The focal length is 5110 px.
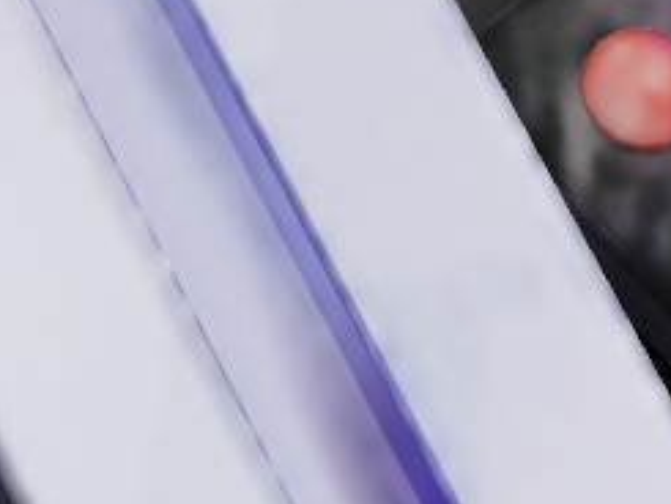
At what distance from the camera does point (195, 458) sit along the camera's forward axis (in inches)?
12.67

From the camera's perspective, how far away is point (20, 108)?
33.0 centimetres

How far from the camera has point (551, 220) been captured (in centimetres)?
32.6

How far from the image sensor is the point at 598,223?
354 mm

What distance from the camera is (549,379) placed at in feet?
1.06

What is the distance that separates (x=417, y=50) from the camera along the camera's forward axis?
1.084ft

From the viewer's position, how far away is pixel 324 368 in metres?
0.34

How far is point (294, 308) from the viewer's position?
33.8 centimetres
